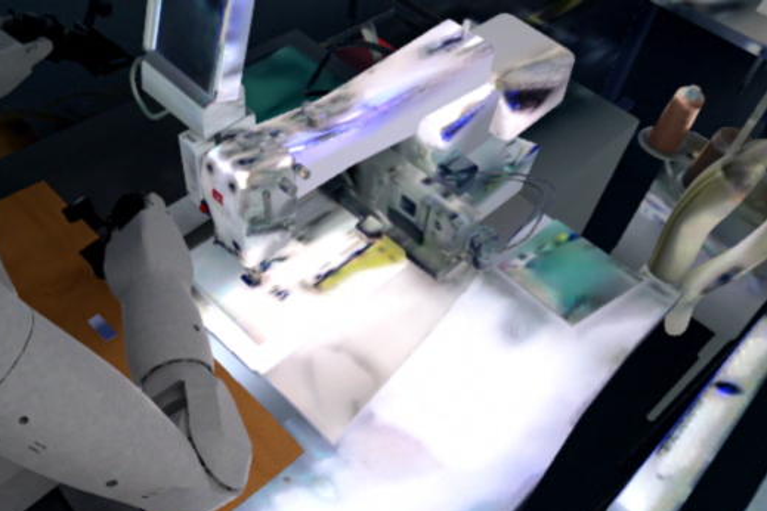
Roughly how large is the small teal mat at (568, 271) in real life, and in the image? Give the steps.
Actual size ~ 20.5 cm
Opposite edges: (529, 240), (608, 304)
Size in pixels = sqrt((608 - 529)**2 + (304 - 240)**2) = 102 px
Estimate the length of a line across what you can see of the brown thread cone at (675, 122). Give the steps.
Actual size ~ 14.8 cm
Opposite edges: (658, 149), (698, 88)
Size in pixels = sqrt((698 - 658)**2 + (149 - 88)**2) = 73 px
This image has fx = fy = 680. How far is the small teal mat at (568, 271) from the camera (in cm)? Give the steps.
Distance from the camera = focal length * actual size / size in pixels = 680 * 20.5 / 102 = 136.7 cm
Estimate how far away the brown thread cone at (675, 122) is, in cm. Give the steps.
Distance from the camera = focal length * actual size / size in pixels = 680 * 14.8 / 73 = 137.9 cm
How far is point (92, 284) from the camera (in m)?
1.24
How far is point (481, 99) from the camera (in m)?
1.32
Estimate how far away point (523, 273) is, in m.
1.36
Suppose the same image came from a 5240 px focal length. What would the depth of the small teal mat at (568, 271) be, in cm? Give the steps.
Distance from the camera = focal length * actual size / size in pixels = 5240 * 20.5 / 102 = 1053.1 cm
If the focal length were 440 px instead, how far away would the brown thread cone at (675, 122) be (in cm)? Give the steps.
Distance from the camera = focal length * actual size / size in pixels = 440 * 14.8 / 73 = 89.2 cm
